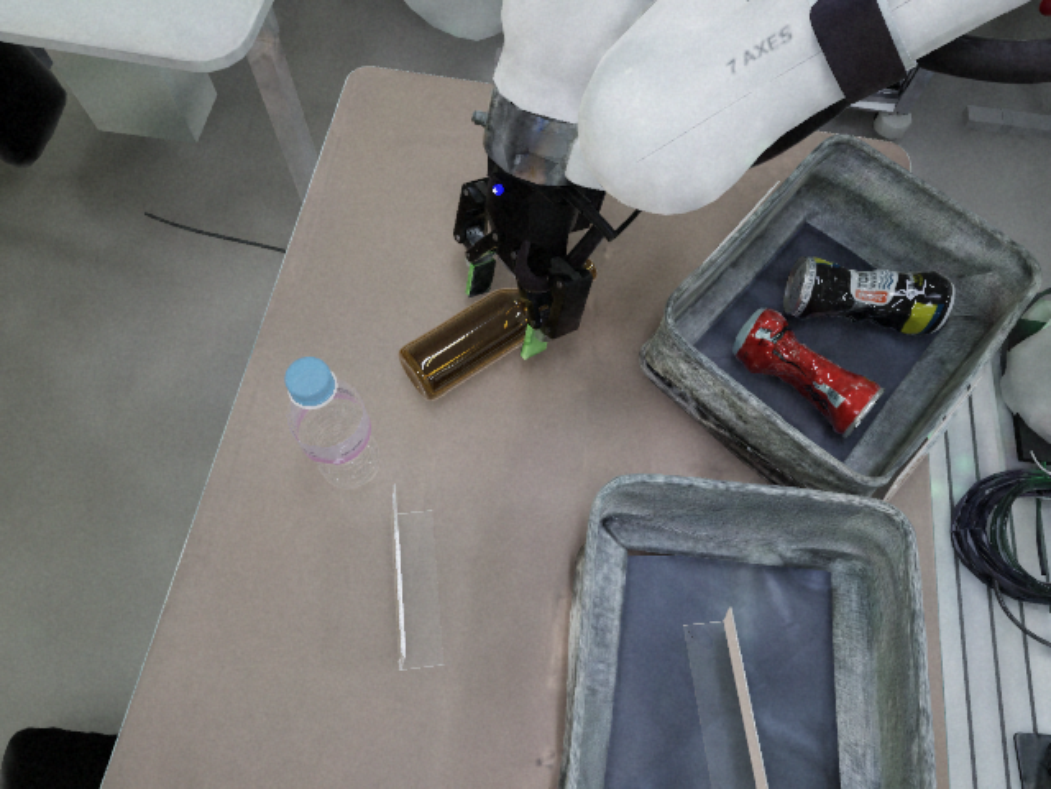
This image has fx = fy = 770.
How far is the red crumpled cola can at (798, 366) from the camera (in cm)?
61.9
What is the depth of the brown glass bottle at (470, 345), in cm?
65.8
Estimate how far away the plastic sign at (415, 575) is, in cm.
59.7
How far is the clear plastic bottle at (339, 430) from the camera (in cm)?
54.4
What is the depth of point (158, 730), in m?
0.56
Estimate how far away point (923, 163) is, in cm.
191.6
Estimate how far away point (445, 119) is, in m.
0.81
